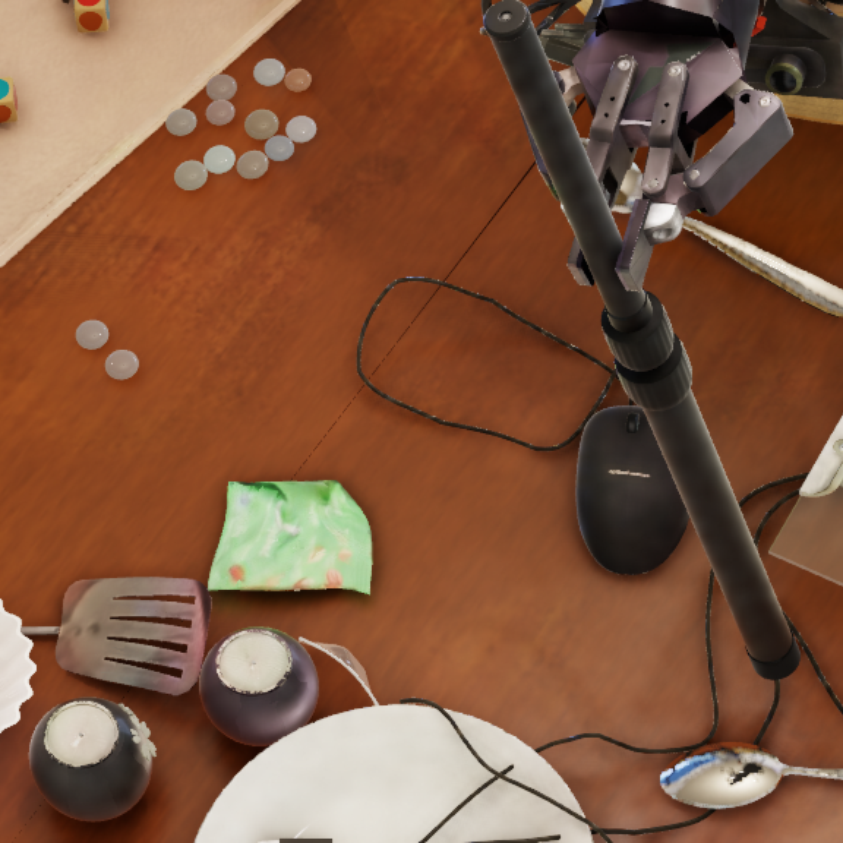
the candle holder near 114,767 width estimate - 0.2 feet
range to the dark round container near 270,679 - 6.7 feet
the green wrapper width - 0.3 feet
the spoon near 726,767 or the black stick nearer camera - the black stick
